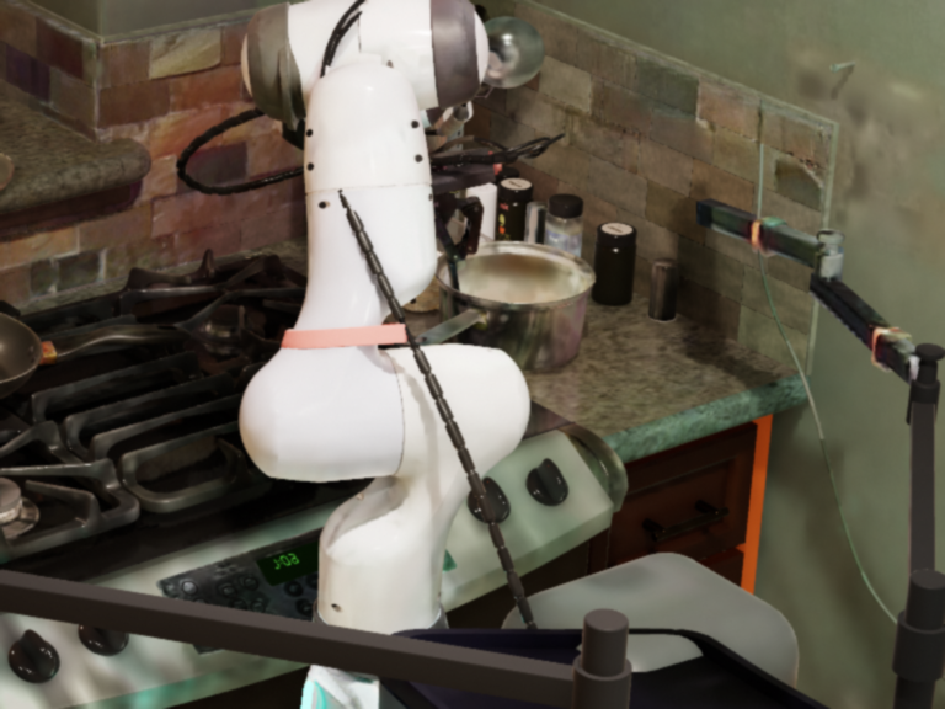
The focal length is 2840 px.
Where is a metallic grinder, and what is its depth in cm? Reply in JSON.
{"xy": [668, 284], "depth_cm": 325.0}
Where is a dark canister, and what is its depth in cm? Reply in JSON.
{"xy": [620, 252], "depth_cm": 327.5}
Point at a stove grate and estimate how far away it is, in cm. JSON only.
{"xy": [111, 383], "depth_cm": 297.3}
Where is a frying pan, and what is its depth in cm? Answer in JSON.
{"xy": [15, 372], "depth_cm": 290.2}
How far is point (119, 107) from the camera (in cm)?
321.4
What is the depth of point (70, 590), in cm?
209.2
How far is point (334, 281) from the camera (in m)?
2.421
